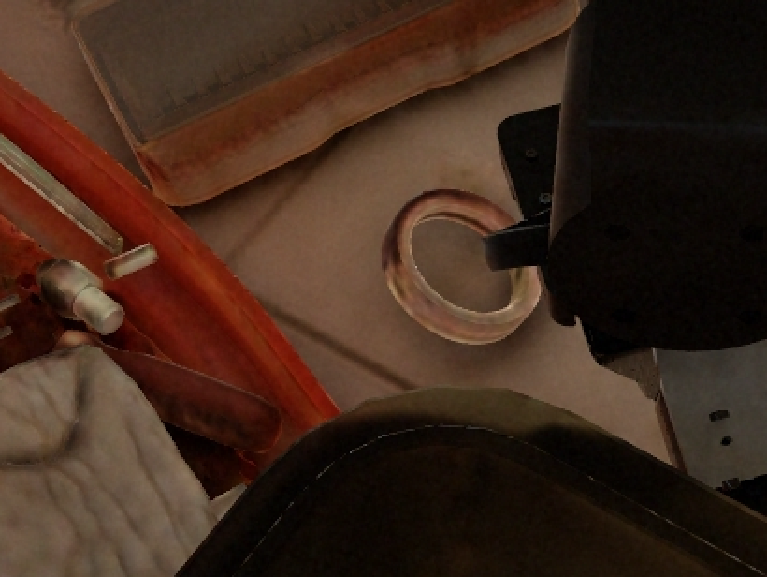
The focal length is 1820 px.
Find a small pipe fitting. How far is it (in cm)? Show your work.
Pixel: (70, 285)
Edges: (39, 266), (119, 326)
Apparent span = sqrt((119 - 39)^2 + (326 - 266)^2) = 100 px
Actual span ≈ 3.6 cm
Depth = focal length * actual span / apparent span = 1820 * 3.6 / 100 = 65.5 cm
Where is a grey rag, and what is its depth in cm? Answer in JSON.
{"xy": [79, 553], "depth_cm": 55.1}
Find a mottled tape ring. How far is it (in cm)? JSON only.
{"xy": [487, 332], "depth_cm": 61.4}
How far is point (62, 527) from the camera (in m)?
0.55
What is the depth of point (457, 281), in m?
0.65
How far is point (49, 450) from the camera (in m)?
0.58
